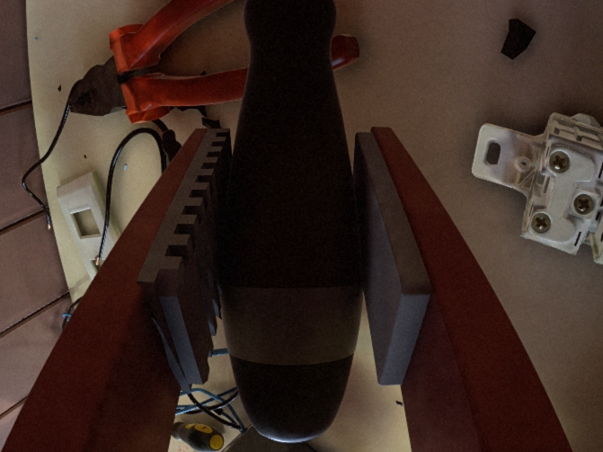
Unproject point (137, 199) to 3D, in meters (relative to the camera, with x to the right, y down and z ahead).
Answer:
(-0.110, -0.018, 0.262)

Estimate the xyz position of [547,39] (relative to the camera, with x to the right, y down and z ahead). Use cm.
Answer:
(8.1, -6.1, 10.8)

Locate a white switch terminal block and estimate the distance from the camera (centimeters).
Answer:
(579, 161), 9.5 centimeters

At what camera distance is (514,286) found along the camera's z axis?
0.488 ft

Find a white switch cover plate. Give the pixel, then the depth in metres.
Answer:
(95, 197), 0.279 metres

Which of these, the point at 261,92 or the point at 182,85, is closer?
the point at 261,92

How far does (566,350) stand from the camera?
145 millimetres

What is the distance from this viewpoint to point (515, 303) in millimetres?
151

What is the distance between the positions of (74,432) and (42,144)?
376mm

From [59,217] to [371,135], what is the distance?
0.374 meters

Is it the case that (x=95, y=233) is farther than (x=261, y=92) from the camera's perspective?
Yes

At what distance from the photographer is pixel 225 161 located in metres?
0.068

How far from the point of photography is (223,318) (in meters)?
0.064

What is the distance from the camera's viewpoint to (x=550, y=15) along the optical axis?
0.104 m

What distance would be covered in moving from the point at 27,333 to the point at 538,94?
0.495 meters

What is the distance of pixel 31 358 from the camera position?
0.392 meters

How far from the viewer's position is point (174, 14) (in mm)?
160

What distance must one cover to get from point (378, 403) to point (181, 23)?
8.73 inches

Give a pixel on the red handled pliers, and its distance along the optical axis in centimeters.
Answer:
(114, 91), 20.5 centimeters

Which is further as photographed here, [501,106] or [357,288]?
[501,106]
